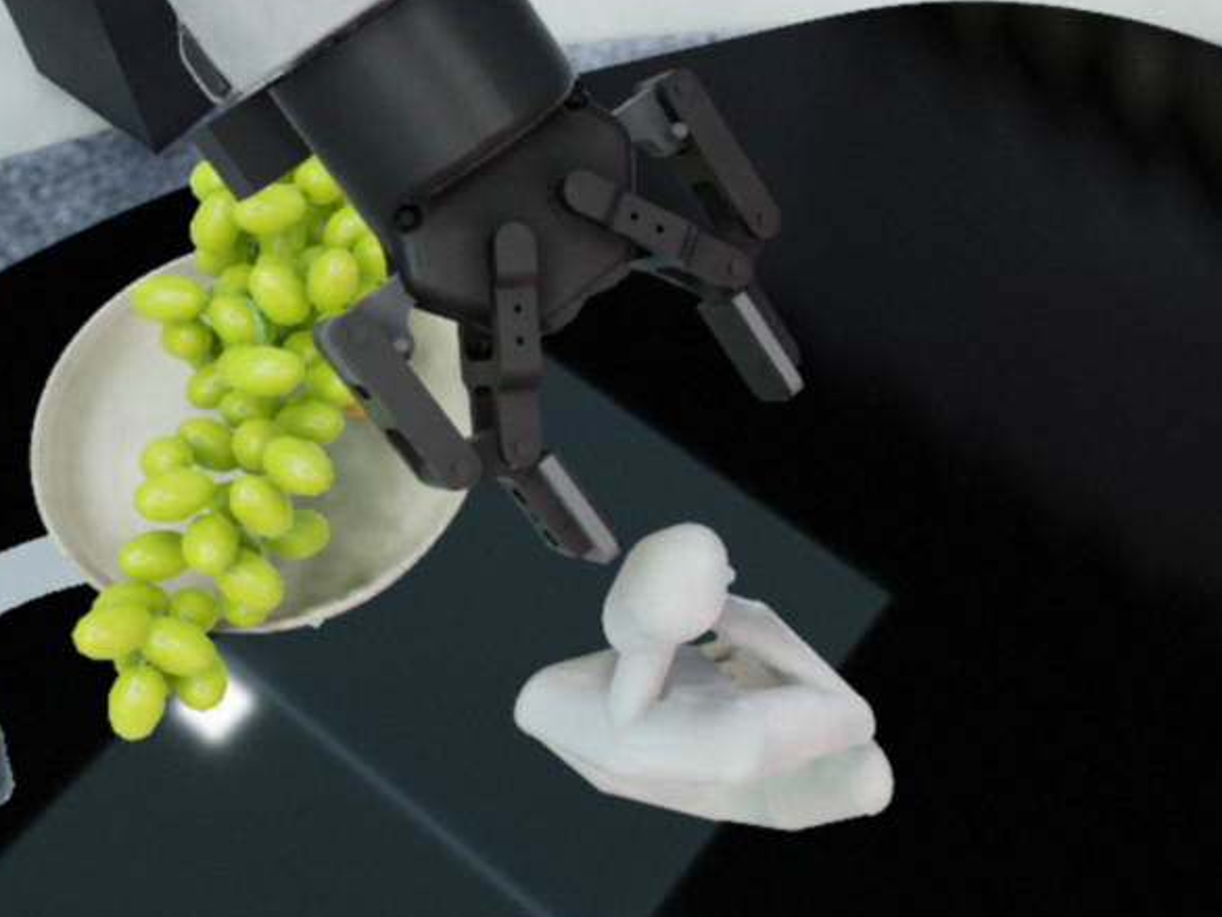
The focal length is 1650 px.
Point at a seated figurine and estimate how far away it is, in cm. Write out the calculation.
Position in the image: (738, 719)
Opposite edges: (658, 806), (794, 633)
Span in pixels = √((794 - 658)² + (806 - 633)²) = 220 px
True span ≈ 7.6 cm
Distance from the camera = focal length · true span / span in pixels = 1650 · 7.6 / 220 = 57.0 cm
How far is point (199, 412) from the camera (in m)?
0.77
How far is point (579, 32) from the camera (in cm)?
139.9
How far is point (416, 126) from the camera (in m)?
0.44
